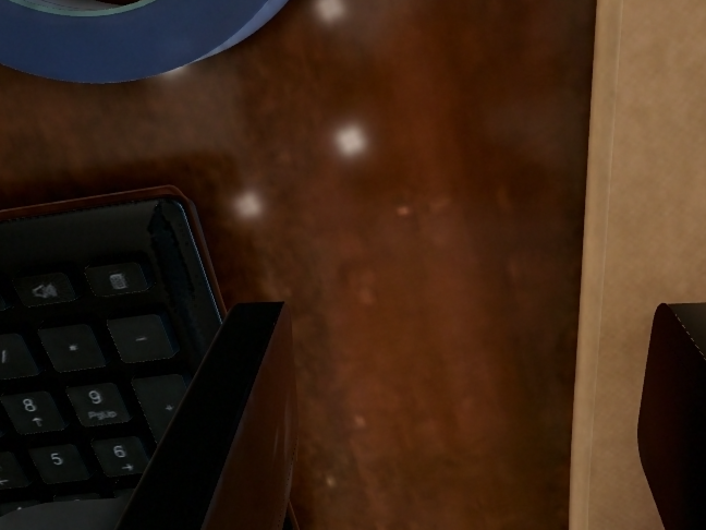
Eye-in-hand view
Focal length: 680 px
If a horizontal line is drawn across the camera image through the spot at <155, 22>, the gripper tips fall below it.
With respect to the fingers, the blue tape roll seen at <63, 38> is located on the left.
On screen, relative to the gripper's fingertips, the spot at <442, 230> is higher.
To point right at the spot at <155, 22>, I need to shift 2.5 inches to the left and 1.2 inches up.
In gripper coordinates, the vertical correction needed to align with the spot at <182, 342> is 2.0 inches down.
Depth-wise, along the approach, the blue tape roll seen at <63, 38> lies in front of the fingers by 3.4 inches.
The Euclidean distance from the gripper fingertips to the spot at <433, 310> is 4.8 inches.
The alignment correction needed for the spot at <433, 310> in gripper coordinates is 0.1 inches to the left and 2.1 inches down.
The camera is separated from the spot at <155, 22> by 5.9 inches.
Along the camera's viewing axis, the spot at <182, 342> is 7.2 inches out.
